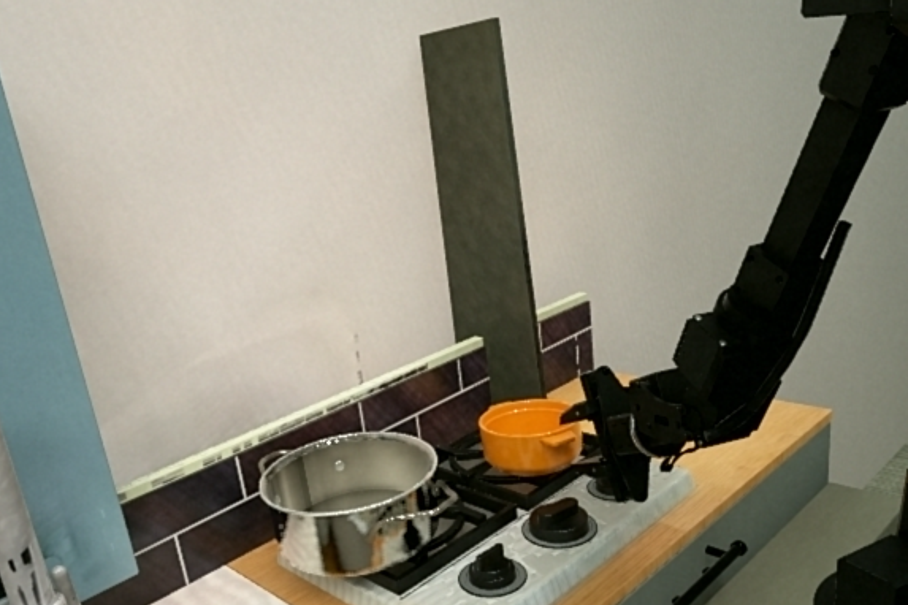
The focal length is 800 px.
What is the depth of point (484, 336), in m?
0.89
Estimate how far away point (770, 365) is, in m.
0.43
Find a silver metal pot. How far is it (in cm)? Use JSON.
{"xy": [385, 491], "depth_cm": 70.0}
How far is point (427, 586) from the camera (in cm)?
60.0
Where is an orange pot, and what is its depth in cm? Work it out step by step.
Location: (528, 425)
Edges: (482, 443), (581, 432)
Span in the image = √((581 − 482)² + (443 − 432)²) = 100 px
Physical span ≈ 8.7 cm
Depth = focal length × physical span ÷ span in the image = 800 × 8.7 ÷ 100 = 69.6 cm
